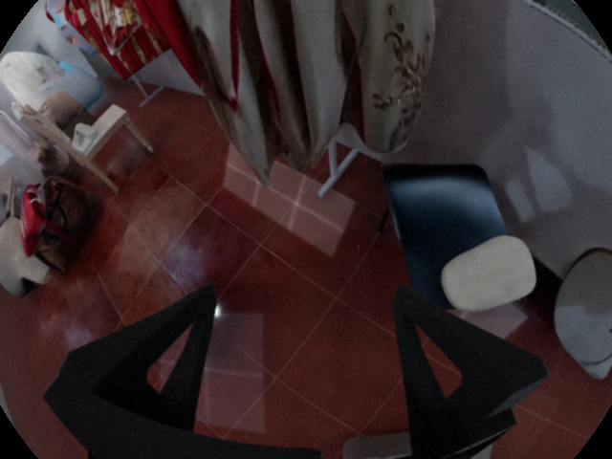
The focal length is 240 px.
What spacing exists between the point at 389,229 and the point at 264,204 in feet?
1.96

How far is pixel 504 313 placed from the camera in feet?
2.56

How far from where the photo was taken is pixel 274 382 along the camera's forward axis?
81.9 centimetres

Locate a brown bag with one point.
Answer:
[67, 203]

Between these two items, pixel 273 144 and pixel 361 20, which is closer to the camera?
pixel 361 20

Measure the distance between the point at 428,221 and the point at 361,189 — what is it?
519 mm

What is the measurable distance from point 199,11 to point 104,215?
1674mm

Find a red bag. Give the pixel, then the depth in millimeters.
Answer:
(34, 205), 883 millimeters

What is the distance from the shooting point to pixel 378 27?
0.38 meters

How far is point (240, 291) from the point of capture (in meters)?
0.99

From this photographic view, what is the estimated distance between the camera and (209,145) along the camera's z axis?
1403 millimetres

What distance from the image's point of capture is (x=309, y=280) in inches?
38.47

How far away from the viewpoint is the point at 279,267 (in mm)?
1017

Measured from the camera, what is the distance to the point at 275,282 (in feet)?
3.25

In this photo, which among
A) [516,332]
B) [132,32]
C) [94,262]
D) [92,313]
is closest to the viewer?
[132,32]

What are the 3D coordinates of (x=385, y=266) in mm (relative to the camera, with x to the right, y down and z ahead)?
(329, 152, 957)

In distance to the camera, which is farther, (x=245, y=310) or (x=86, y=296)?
(x=86, y=296)

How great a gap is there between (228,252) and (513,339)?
1384 mm

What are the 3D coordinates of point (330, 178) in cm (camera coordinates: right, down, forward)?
(11.6, -24.3, 113.3)
